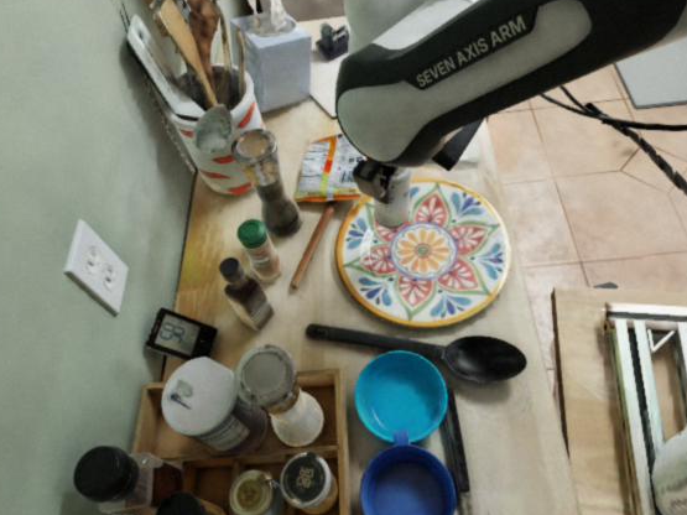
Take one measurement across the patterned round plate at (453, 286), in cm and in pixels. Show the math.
True size ≈ 26.4 cm
Edges: (343, 285), (504, 223)
Apparent size = √((504 − 343)² + (285 − 223)²) = 173 px
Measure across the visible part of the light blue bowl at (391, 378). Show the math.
True size ≈ 11.6 cm
Edges: (354, 396), (446, 396)
Apparent size = 446 − 354 = 92 px
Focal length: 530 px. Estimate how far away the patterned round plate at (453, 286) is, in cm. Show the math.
Distance = focal length × true size / apparent size = 530 × 26.4 / 173 = 80.9 cm
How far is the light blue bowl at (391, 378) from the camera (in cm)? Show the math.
Distance = focal length × true size / apparent size = 530 × 11.6 / 92 = 66.8 cm
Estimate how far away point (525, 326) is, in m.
0.737
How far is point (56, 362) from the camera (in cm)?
54.5
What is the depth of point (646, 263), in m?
1.759
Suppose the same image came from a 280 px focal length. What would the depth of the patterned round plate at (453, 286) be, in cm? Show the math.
Distance = focal length × true size / apparent size = 280 × 26.4 / 173 = 42.7 cm
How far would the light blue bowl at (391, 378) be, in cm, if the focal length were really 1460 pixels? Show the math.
Distance = focal length × true size / apparent size = 1460 × 11.6 / 92 = 184.1 cm
